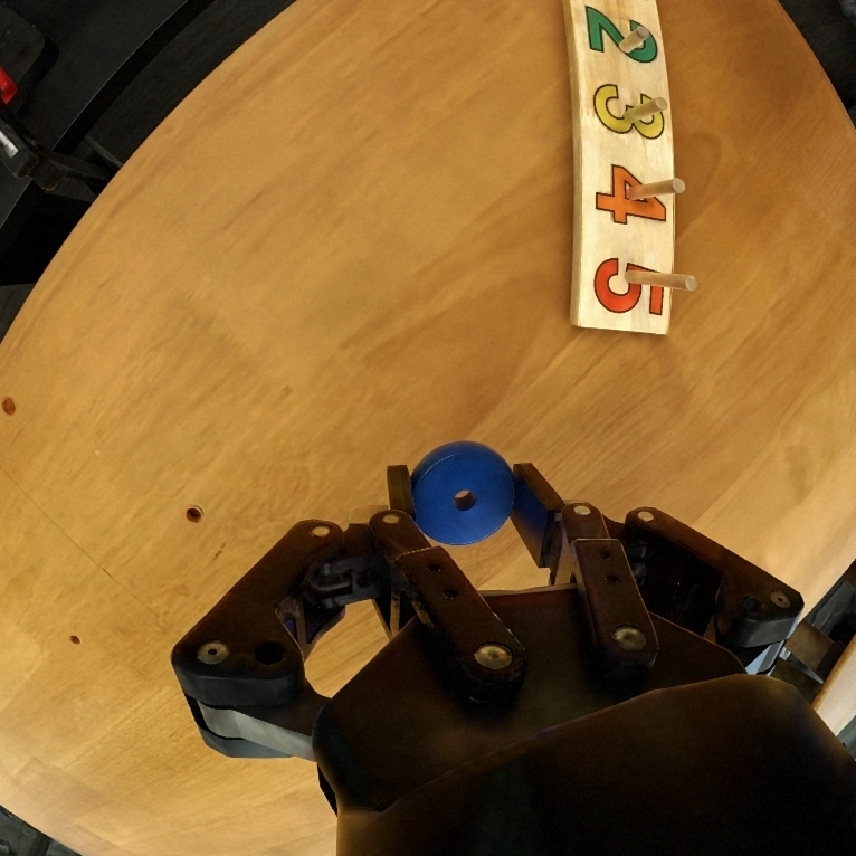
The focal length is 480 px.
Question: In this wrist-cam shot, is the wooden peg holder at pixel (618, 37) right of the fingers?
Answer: yes

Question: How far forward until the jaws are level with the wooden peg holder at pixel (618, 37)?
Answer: 5.8 centimeters

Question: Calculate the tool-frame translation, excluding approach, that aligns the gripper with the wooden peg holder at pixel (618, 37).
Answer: 9.3 centimeters right, 20.9 centimeters up

